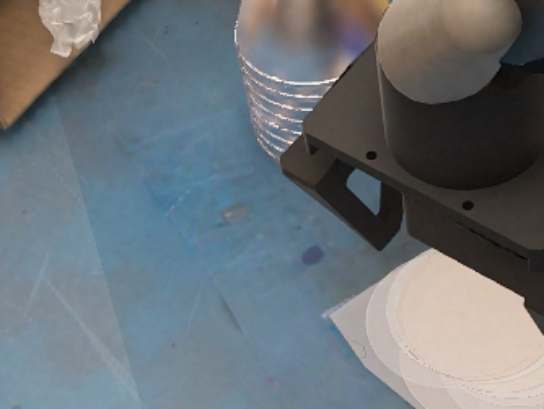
Estimate the camera's range to the surface at (520, 263). Answer in cm. A rough figure will do. 47 cm
The surface at (487, 98) and the white disc at (398, 338): which of them is farther from the lens? The white disc at (398, 338)
How far off is the surface at (321, 69) from whoever took this picture? Answer in cm. A rough figure will do. 59 cm
I'd like the distance from the camera to the surface at (307, 0). Answer in cm. A rough figure will do. 58 cm
Estimate the distance between the camera and the surface at (473, 167). Answer in cm. A rough figure will do. 46 cm
How far is the surface at (30, 189) from where the picture was taken? Answer in cm. A rough figure will do. 66 cm
how far away is the surface at (307, 0) from the white disc at (398, 338)
Answer in cm. A rough figure will do. 14 cm
Checking: how far is the surface at (21, 93) from my camera right now? Answer in cm. A rough figure will do. 68 cm
